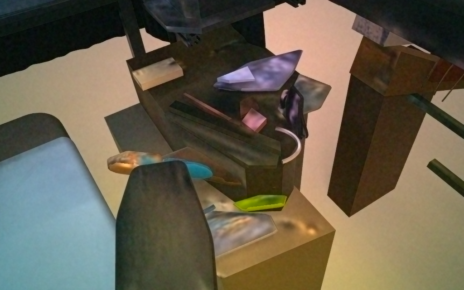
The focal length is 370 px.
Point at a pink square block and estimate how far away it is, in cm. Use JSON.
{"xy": [251, 120], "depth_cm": 62.1}
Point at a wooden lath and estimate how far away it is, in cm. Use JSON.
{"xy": [202, 106], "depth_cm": 65.8}
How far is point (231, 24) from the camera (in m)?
0.867
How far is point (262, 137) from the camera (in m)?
0.591
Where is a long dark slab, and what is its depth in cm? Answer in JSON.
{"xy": [241, 154], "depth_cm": 57.6}
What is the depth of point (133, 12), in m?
1.411
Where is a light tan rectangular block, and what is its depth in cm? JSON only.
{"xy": [167, 66], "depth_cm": 74.4}
